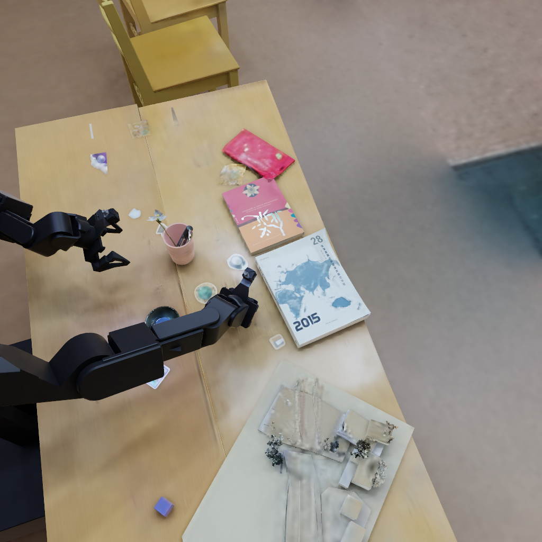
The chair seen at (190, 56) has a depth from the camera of 2.22 meters.
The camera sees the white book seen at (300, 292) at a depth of 1.33 meters.
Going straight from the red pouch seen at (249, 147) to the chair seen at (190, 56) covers 0.88 meters.
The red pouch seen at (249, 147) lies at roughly 1.60 meters from the camera.
